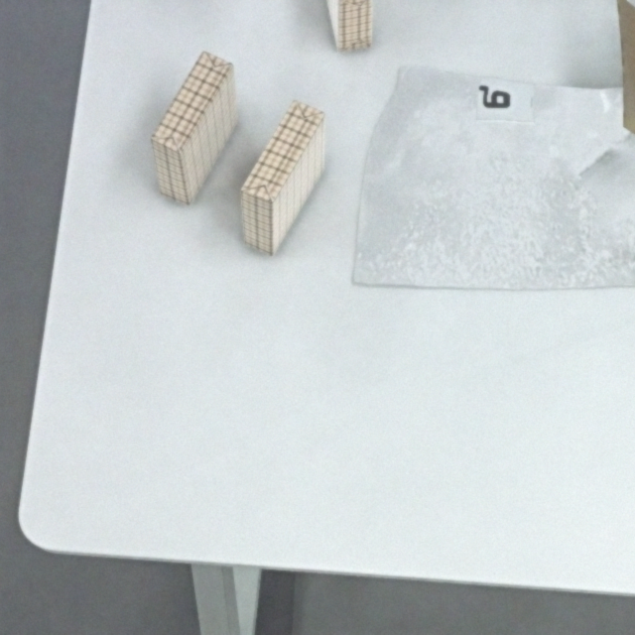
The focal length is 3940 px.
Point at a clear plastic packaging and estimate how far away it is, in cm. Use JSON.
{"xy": [577, 200], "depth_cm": 353.7}
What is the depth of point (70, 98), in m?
4.489
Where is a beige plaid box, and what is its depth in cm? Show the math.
Pixel: (190, 130)
Edge pixels: (159, 190), (231, 63)
Size in pixels = √((231 - 159)² + (190 - 63)²) = 146 px
Real size ≈ 13.5 cm
Depth = focal length · real size / size in pixels = 3940 · 13.5 / 146 = 364.3 cm
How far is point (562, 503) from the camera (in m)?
3.412
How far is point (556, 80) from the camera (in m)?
3.596
